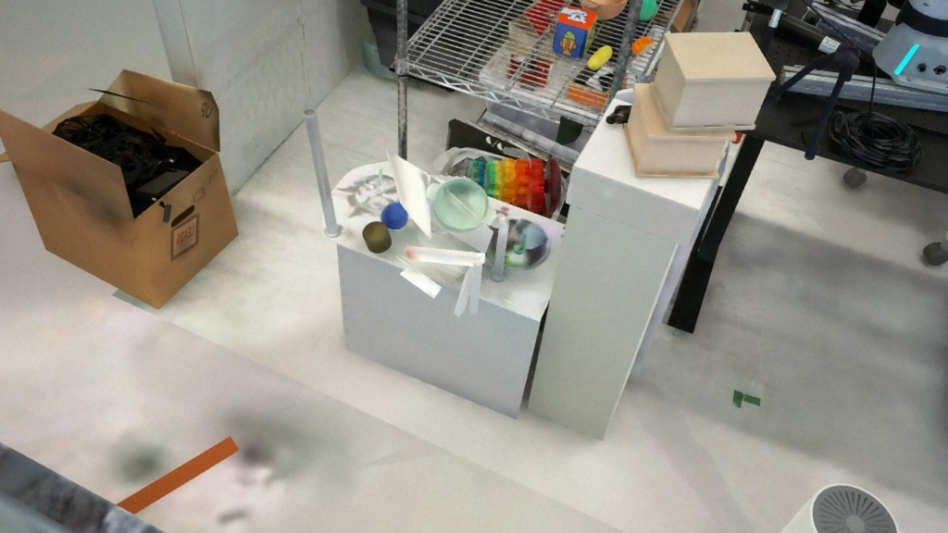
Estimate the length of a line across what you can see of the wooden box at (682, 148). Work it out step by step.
True size: about 18.8 cm
Edges: (626, 123), (717, 164)
Size in the image = sqrt((717 - 626)^2 + (164 - 123)^2) = 100 px
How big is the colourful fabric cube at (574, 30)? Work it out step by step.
True size: about 12.1 cm
Edges: (569, 57), (579, 7)
Size in the image = sqrt((579 - 569)^2 + (57 - 7)^2) = 51 px
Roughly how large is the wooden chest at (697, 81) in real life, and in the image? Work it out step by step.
True size: about 22.1 cm
Edges: (650, 83), (774, 79)
Size in the image = sqrt((774 - 650)^2 + (83 - 79)^2) = 124 px
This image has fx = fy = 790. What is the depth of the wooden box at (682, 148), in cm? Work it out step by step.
Distance from the camera = focal length * true size / size in the image = 790 * 18.8 / 100 = 148.5 cm
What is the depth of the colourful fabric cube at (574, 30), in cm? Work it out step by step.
Distance from the camera = focal length * true size / size in the image = 790 * 12.1 / 51 = 187.4 cm
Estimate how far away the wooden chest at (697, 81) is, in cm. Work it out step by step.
Distance from the camera = focal length * true size / size in the image = 790 * 22.1 / 124 = 140.8 cm
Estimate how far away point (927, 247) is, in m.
2.490
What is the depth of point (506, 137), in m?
2.511
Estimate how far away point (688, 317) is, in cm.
219.2
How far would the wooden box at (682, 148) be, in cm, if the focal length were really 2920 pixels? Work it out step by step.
Distance from the camera = focal length * true size / size in the image = 2920 * 18.8 / 100 = 549.0 cm
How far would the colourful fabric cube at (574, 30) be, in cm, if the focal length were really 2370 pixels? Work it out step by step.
Distance from the camera = focal length * true size / size in the image = 2370 * 12.1 / 51 = 562.3 cm
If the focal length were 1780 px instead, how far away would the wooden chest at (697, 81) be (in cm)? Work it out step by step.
Distance from the camera = focal length * true size / size in the image = 1780 * 22.1 / 124 = 317.2 cm
